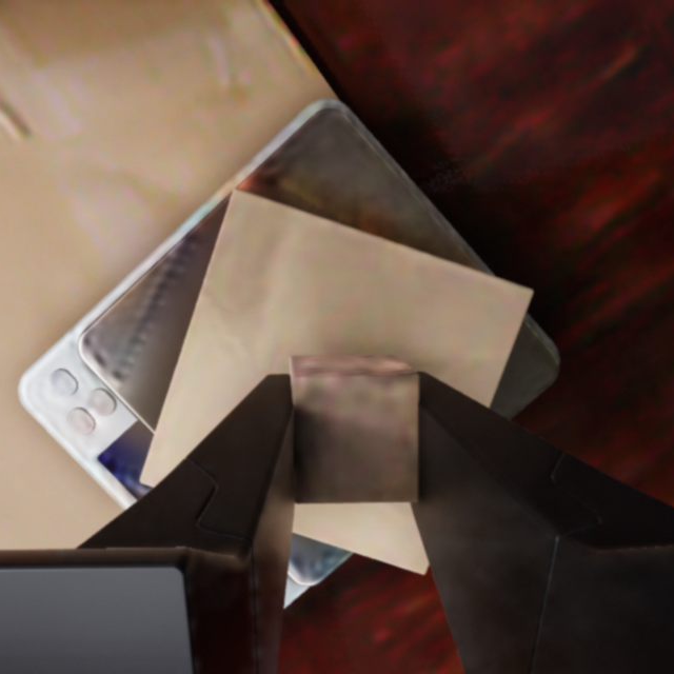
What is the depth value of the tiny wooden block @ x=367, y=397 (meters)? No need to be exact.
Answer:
0.09
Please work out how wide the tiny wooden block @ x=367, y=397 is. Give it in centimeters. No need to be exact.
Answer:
2
